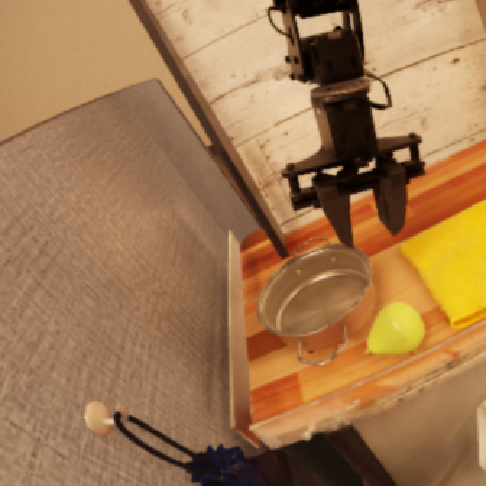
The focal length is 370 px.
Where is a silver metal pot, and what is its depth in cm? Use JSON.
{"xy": [323, 301], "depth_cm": 31.7}
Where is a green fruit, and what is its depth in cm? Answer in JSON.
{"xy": [389, 340], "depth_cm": 22.3}
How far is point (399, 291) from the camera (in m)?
0.284
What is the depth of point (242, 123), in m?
0.357
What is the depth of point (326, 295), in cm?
32.1
